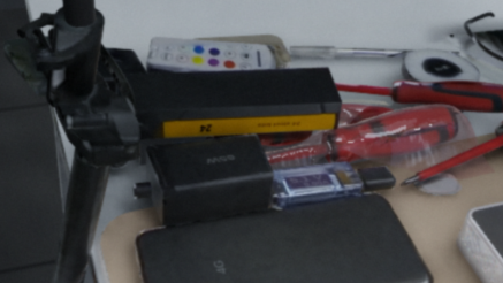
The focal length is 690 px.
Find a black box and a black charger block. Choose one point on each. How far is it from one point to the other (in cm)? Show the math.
Black box: pixel (216, 113), depth ~ 44.1 cm
Black charger block: pixel (212, 180), depth ~ 40.9 cm
Offset in the image plane ~ 3.7 cm
Depth offset = 44.1 - 40.9 = 3.2 cm
Distance = sqrt(offset in the image plane**2 + depth offset**2) = sqrt(3.7**2 + 3.2**2) = 4.9 cm
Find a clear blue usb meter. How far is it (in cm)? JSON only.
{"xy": [307, 177], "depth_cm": 44.6}
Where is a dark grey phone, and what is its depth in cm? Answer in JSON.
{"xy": [219, 257], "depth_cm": 39.7}
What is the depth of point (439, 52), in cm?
56.0
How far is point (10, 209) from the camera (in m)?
1.358
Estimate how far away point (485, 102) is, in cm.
49.1
